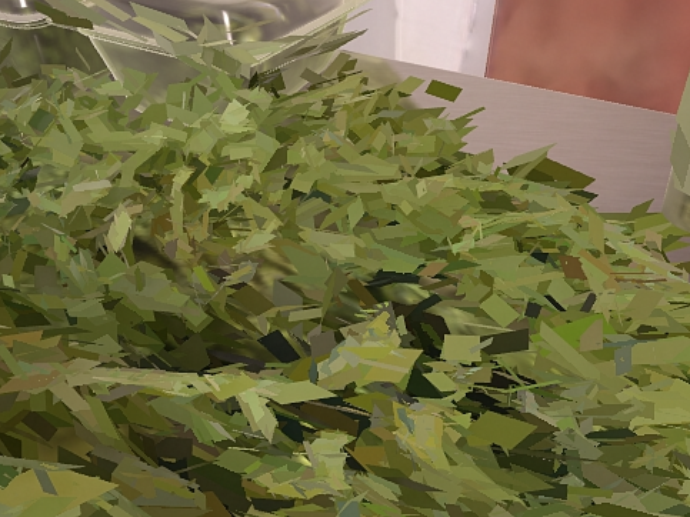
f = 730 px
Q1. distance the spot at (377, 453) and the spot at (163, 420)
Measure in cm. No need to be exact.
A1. 4 centimetres

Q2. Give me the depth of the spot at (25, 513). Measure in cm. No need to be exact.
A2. 7 centimetres

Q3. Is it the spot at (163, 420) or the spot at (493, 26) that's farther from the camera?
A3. the spot at (493, 26)

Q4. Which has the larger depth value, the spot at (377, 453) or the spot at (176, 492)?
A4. the spot at (377, 453)

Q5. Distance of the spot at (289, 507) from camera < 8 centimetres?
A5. no

